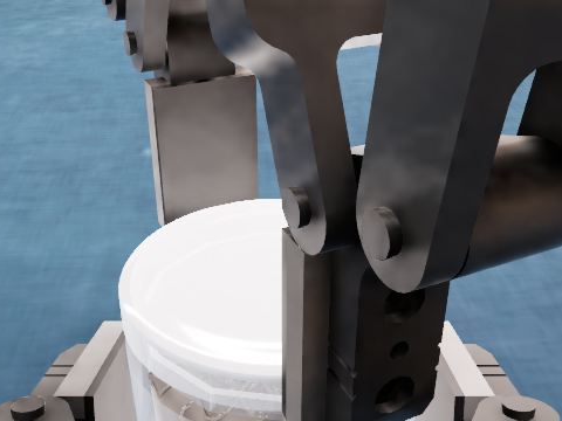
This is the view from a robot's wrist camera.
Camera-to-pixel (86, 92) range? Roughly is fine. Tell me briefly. Along the camera's viewing axis, pixel (86, 92) is 34 centimeters out.
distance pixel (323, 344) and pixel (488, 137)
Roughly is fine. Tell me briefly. The segment joining pixel (323, 344) and pixel (488, 137) has a length of 5 centimeters.
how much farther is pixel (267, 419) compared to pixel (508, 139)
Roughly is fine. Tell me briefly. Along the optical axis, pixel (267, 419) is offset behind pixel (508, 139) by 5 centimeters.
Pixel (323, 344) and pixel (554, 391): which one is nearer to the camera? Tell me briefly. Looking at pixel (323, 344) and pixel (554, 391), what sits nearer the lens is pixel (323, 344).
